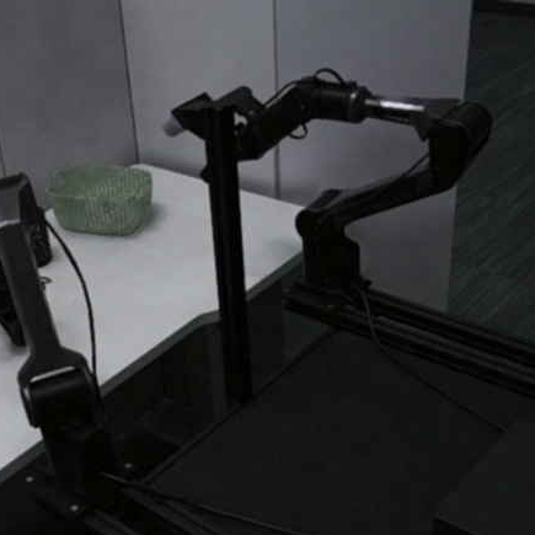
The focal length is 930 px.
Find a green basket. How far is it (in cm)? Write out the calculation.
Pixel: (79, 218)
Endpoints: (48, 195), (151, 204)
Apparent span = √((151 − 48)² + (204 − 195)²) = 103 px
Physical span ≈ 21.8 cm
Depth = focal length × physical span / apparent span = 930 × 21.8 / 103 = 196.8 cm
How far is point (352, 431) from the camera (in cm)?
137.8
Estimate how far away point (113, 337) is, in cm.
164.3
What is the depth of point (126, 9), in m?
2.050
